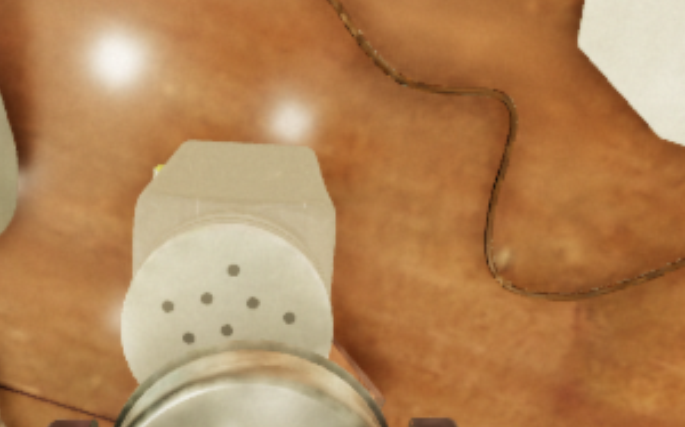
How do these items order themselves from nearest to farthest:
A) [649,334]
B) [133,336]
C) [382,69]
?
1. [133,336]
2. [382,69]
3. [649,334]

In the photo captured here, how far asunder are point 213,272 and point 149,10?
118 millimetres

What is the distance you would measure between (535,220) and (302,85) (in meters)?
0.086

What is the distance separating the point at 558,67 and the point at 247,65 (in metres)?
0.094

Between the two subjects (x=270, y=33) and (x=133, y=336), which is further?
(x=270, y=33)

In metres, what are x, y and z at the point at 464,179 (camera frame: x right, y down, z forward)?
(0.038, -0.011, 0.244)

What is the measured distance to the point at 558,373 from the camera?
0.262 meters

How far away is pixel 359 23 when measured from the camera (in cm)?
22.9

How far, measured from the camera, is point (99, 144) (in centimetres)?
22.9

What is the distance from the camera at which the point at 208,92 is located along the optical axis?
229 millimetres

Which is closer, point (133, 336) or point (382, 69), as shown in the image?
point (133, 336)

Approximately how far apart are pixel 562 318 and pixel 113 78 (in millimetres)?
163

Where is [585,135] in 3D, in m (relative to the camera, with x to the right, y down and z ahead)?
(0.075, -0.024, 0.244)

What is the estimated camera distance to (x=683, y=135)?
22.9 centimetres

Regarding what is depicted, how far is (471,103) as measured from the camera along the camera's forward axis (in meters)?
0.238

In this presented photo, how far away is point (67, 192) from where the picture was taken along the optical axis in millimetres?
232

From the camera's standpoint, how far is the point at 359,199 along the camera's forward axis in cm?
24.2

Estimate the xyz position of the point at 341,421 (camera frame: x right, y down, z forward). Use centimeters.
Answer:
(0.0, 2.8, 10.3)

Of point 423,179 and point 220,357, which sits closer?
point 220,357

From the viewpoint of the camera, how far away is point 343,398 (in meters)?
0.104

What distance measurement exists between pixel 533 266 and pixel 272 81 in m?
0.103

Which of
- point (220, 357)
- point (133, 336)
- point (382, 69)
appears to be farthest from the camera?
point (382, 69)
